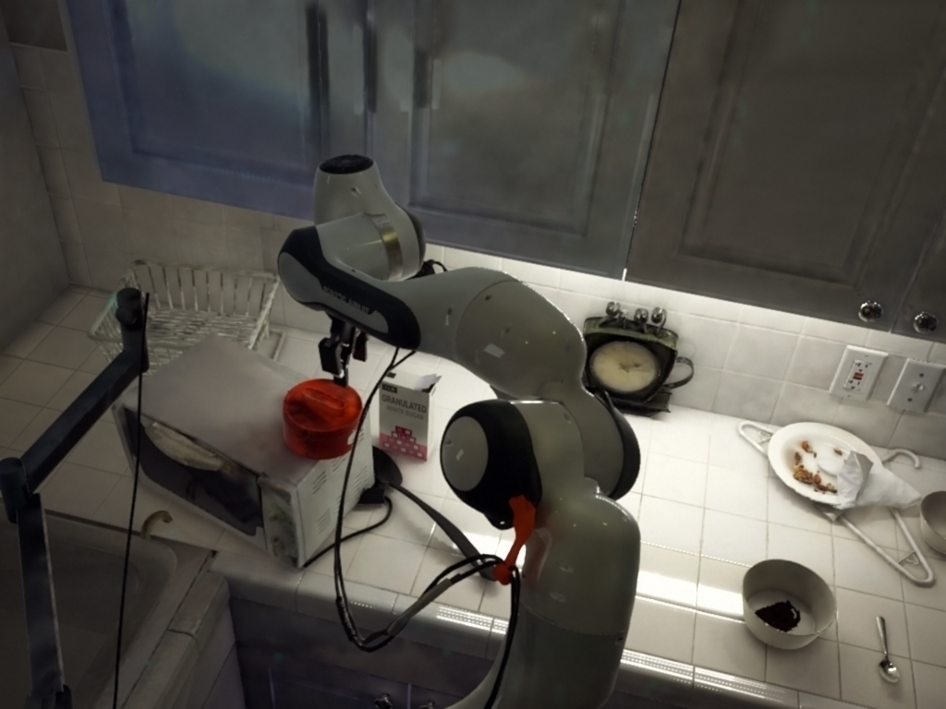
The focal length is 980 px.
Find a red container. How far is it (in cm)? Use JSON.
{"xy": [321, 420], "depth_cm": 147.9}
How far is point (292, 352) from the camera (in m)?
1.99
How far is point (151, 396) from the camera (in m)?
1.57
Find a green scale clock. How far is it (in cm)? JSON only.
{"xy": [625, 374], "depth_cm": 186.2}
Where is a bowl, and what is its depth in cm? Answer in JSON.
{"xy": [778, 585], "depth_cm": 158.8}
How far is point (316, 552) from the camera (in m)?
1.61
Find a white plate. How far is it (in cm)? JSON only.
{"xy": [781, 439], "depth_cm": 183.9}
